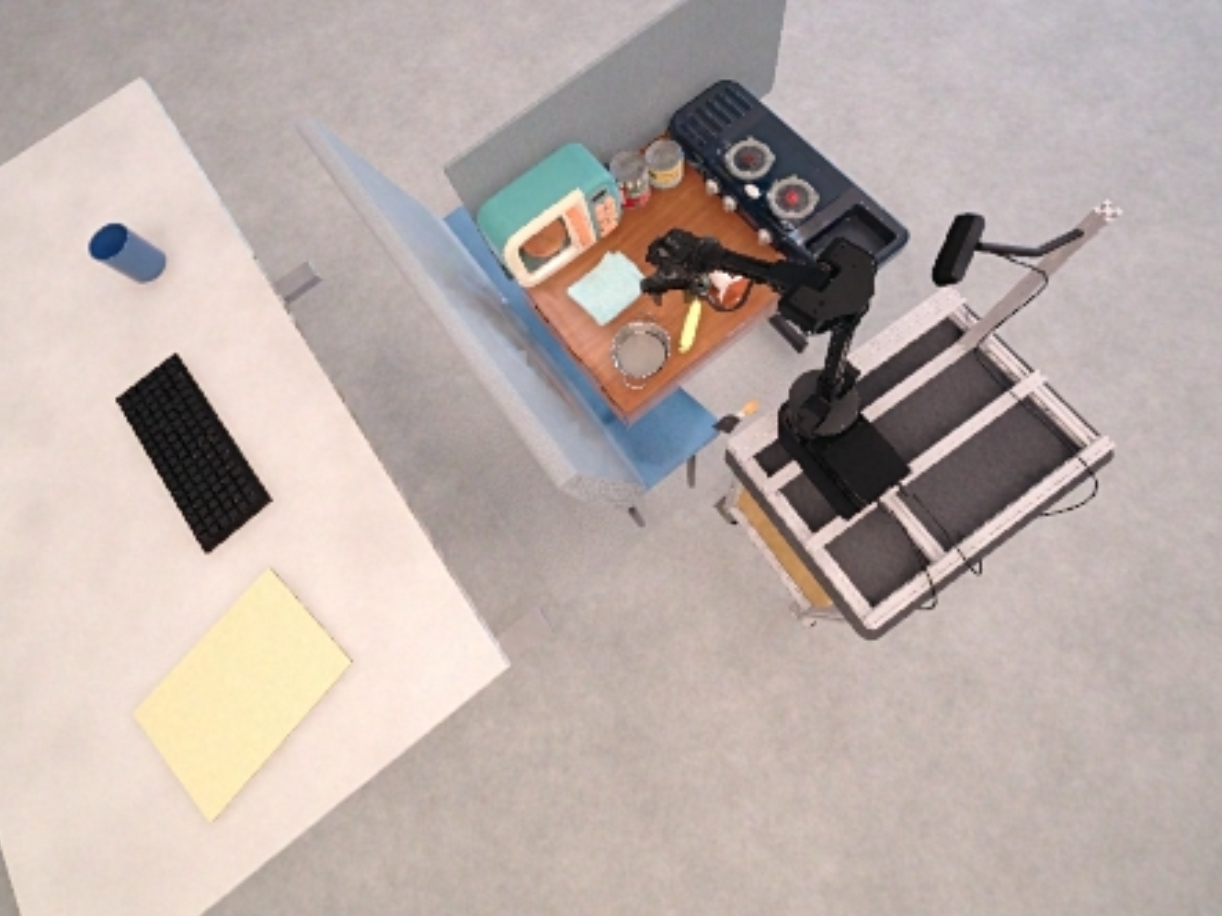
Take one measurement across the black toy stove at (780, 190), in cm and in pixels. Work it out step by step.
Actual size ~ 18.4 cm
Edges: (750, 226), (817, 149)
Size in pixels = sqrt((817 - 750)**2 + (226 - 149)**2) = 102 px
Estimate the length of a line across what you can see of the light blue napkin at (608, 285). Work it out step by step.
Actual size ~ 12.4 cm
Edges: (584, 310), (632, 262)
Size in pixels = sqrt((632 - 584)**2 + (310 - 262)**2) = 68 px
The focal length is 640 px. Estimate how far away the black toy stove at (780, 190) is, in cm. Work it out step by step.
Depth = focal length * actual size / size in pixels = 640 * 18.4 / 102 = 115.5 cm
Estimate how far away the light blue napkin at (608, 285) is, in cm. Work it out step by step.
Depth = focal length * actual size / size in pixels = 640 * 12.4 / 68 = 116.7 cm
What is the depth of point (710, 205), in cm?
118.3
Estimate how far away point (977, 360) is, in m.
1.066
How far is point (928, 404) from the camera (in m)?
1.053
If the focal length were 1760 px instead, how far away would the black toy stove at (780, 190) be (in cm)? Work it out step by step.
Depth = focal length * actual size / size in pixels = 1760 * 18.4 / 102 = 317.5 cm
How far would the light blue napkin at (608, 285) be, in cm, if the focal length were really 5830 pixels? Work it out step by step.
Depth = focal length * actual size / size in pixels = 5830 * 12.4 / 68 = 1063.1 cm
